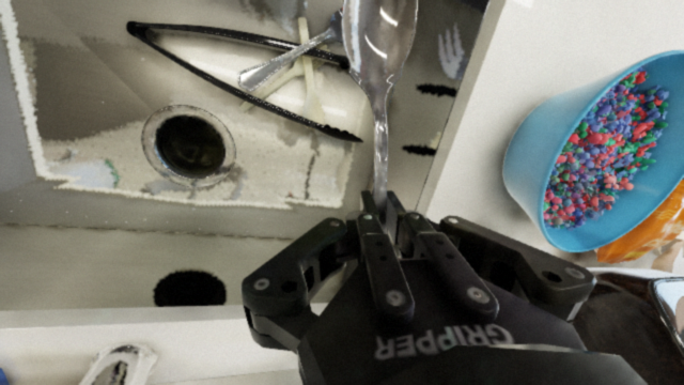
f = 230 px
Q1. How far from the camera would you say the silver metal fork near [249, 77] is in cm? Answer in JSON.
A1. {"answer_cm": 28.0}

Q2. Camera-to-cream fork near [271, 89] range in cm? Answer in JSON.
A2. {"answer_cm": 31.9}

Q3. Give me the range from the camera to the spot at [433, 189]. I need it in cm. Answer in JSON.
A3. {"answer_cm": 24.7}

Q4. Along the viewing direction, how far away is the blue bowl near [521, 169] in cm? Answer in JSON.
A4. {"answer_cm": 21.7}

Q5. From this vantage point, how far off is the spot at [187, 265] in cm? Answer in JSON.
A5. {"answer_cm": 30.9}

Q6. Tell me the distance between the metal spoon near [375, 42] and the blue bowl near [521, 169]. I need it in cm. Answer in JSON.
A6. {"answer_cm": 17.8}

